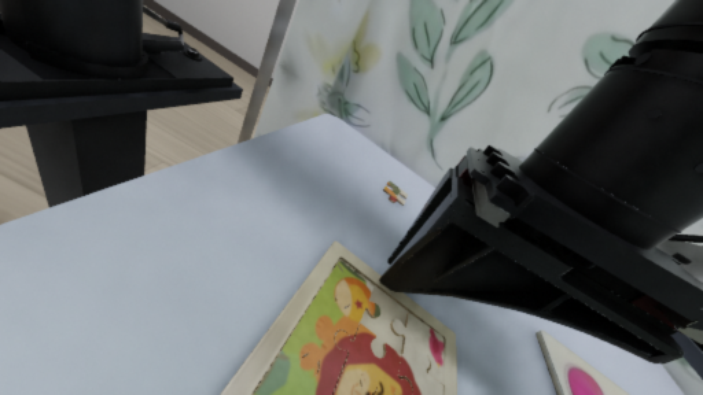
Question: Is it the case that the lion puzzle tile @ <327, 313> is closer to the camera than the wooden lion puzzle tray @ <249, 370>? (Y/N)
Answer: N

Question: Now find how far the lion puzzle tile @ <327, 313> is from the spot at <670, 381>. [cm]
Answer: Looks like 50.4 centimetres.

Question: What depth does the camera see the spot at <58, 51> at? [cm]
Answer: 14.3 centimetres from the camera.

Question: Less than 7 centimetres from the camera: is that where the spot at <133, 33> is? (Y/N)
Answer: N

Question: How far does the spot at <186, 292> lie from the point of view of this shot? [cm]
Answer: Estimated at 11.0 centimetres.

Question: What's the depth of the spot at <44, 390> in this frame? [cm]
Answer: It's 7.3 centimetres away.

